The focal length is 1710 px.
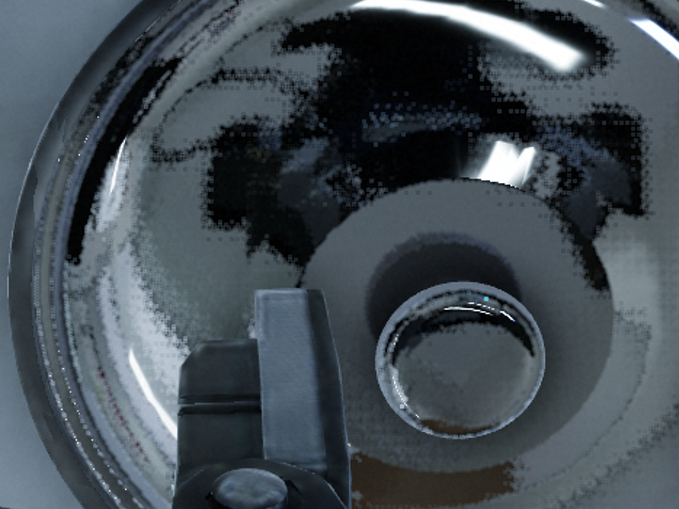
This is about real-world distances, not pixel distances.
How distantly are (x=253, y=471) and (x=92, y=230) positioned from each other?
0.071 meters

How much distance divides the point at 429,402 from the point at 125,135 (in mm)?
43

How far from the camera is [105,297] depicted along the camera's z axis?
0.191 metres

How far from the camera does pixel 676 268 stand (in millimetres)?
191

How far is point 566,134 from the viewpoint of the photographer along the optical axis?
18.4 cm

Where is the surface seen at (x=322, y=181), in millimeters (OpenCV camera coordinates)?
(-2, -8, 184)

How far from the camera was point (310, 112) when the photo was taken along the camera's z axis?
0.597ft

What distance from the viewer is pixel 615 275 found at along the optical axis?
7.47 inches

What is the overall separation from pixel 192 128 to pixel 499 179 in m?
0.033

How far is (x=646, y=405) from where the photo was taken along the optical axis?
0.198 metres

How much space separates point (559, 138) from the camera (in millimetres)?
184

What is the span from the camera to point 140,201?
186 millimetres

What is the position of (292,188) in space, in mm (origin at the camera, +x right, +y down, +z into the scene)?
(-5, -7, 184)

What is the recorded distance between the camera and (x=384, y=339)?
181mm

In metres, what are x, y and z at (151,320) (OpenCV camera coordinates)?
(-0.021, 0.007, 0.191)
